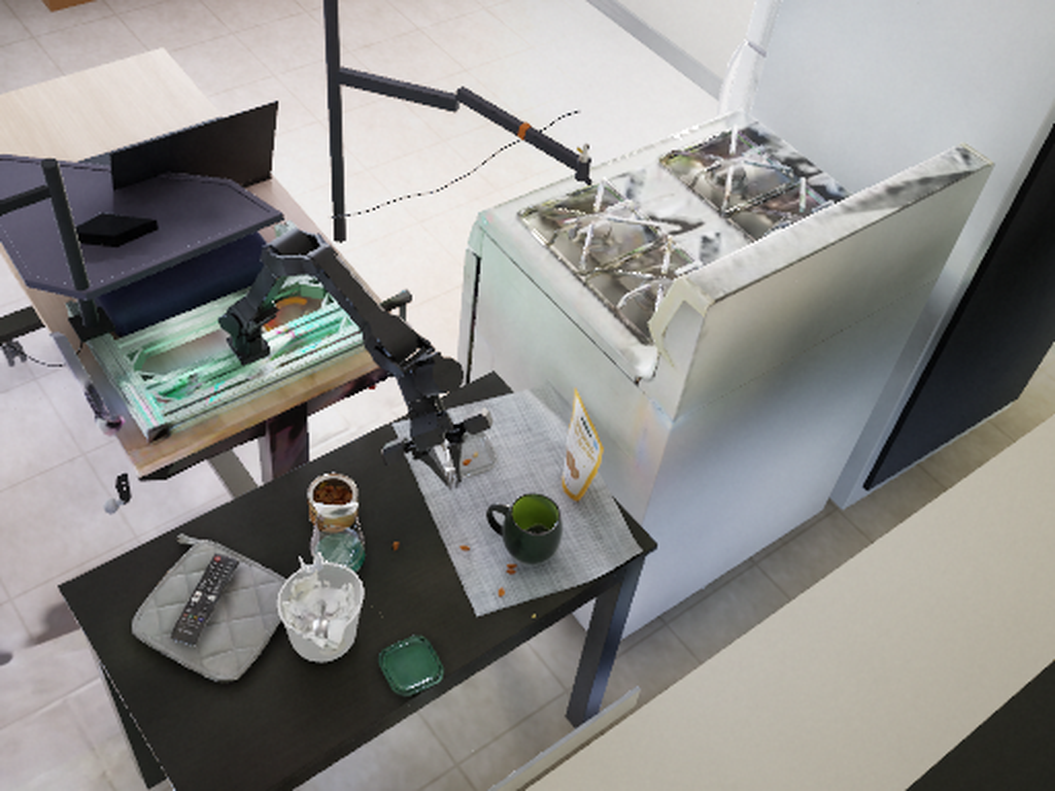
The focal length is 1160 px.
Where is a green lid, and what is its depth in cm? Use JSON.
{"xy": [398, 666], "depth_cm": 189.4}
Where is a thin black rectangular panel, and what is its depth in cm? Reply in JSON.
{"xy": [215, 139], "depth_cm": 243.1}
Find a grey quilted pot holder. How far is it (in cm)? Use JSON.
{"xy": [246, 608], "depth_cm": 191.6}
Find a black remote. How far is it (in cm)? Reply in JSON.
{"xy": [223, 567], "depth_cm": 194.3}
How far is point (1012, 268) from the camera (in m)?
2.551
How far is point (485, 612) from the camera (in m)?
1.975
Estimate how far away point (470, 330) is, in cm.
264.8
